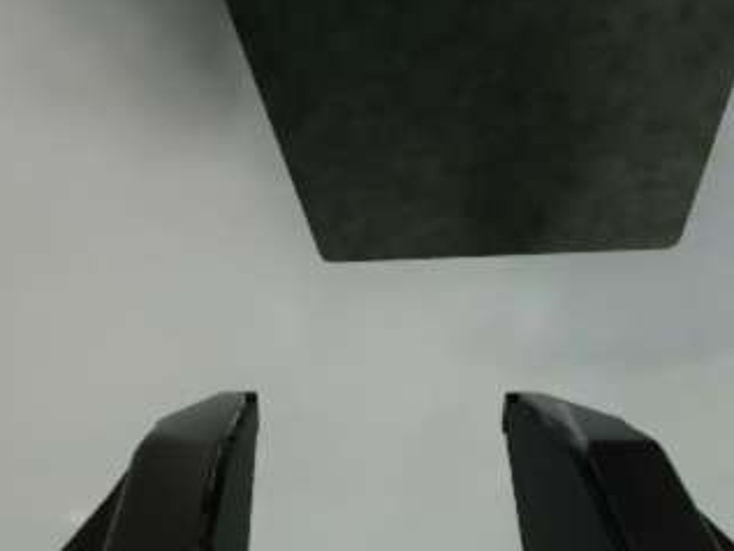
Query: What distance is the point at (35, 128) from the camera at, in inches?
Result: 5.4 inches
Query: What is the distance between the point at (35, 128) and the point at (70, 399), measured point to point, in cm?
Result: 7.3 centimeters
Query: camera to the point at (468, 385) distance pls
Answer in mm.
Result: 188 millimeters
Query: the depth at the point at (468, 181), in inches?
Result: 4.3 inches
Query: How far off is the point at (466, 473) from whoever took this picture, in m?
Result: 0.215 meters
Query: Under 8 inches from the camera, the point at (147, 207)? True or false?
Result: true
